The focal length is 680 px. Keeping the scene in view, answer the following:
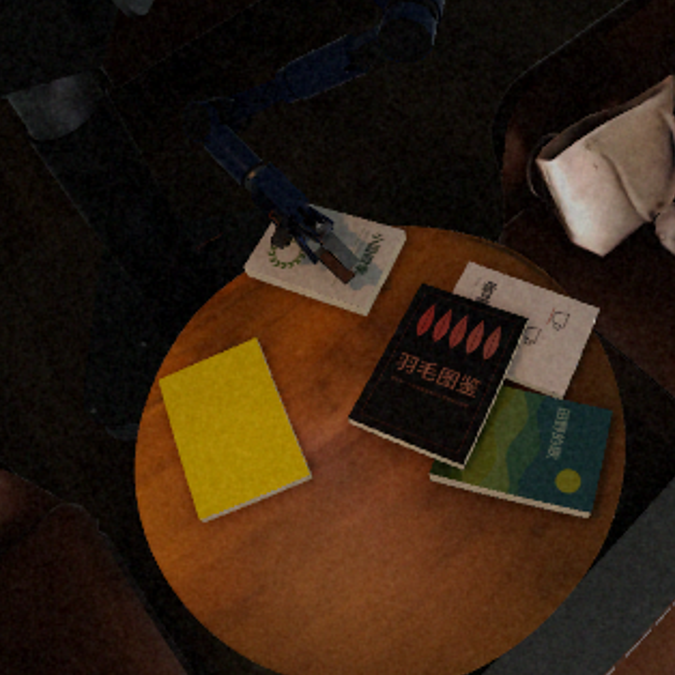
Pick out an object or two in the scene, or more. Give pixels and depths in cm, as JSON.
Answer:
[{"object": "beige handbag", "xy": [585, 181], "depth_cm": 126.9}, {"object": "yellow book", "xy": [250, 439], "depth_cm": 93.6}, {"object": "black book", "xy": [461, 372], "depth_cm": 89.8}, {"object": "white book", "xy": [555, 345], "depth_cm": 91.4}]

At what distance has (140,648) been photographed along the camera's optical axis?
3.823 ft

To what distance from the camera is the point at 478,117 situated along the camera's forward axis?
215.4 cm

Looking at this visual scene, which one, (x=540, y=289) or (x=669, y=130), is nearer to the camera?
(x=540, y=289)

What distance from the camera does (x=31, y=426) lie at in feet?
6.256

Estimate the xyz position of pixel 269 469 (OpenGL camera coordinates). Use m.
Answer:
(-0.092, -0.181, -0.910)

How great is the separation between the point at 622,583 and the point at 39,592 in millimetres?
1176

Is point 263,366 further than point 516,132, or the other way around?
point 516,132

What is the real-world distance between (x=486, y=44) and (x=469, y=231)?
2.920 feet

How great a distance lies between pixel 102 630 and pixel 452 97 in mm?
1943

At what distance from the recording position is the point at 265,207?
970 mm

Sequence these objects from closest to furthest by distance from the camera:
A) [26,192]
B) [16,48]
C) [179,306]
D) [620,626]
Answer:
1. [16,48]
2. [620,626]
3. [179,306]
4. [26,192]

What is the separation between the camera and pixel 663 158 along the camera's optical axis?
1.275 m

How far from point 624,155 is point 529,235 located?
0.898 ft

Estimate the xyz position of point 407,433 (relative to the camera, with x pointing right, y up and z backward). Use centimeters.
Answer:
(8.9, -12.4, -86.8)

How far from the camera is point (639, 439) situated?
1.556 meters

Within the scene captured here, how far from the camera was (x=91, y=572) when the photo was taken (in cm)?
124.6

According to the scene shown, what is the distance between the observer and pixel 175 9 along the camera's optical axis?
7.137 feet
